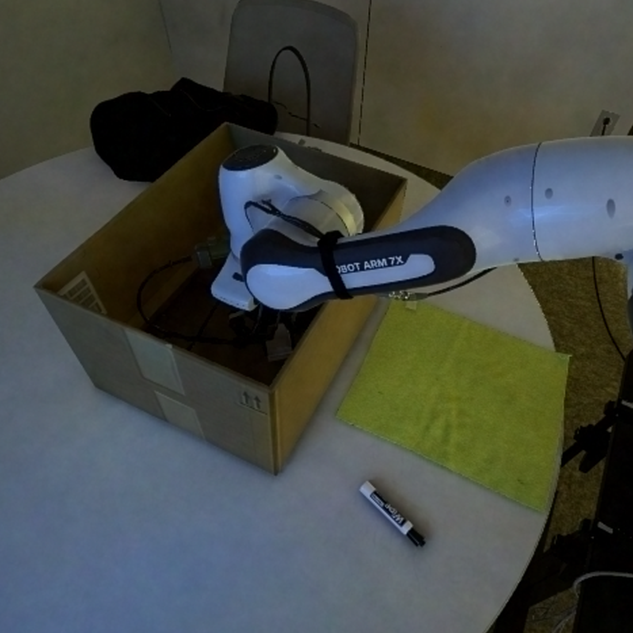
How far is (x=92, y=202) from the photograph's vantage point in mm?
1185

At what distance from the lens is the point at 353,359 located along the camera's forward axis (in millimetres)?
910

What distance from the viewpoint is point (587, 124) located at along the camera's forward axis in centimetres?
199.7

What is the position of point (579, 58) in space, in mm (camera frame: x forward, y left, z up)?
(1861, -1008, 986)

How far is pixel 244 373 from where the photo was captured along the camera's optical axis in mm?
878

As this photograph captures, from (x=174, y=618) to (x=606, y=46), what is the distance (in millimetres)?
2199

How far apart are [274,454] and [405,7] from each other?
80.79 inches

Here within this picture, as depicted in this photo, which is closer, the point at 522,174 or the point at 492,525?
the point at 522,174

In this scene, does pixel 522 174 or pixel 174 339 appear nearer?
pixel 522 174

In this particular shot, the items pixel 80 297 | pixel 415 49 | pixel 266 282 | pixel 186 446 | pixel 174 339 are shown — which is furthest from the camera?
pixel 415 49

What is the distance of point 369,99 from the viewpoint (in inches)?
95.50

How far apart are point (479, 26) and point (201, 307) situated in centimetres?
174.4

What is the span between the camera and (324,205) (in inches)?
22.21

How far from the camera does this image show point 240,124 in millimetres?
1244

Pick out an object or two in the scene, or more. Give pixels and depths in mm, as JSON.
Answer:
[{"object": "yellow cloth", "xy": [450, 372], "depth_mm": 890}]

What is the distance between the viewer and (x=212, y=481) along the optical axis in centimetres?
76.5

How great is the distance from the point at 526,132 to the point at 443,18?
23.14 inches

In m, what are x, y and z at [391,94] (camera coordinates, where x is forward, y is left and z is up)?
(2.349, -0.356, 1.056)
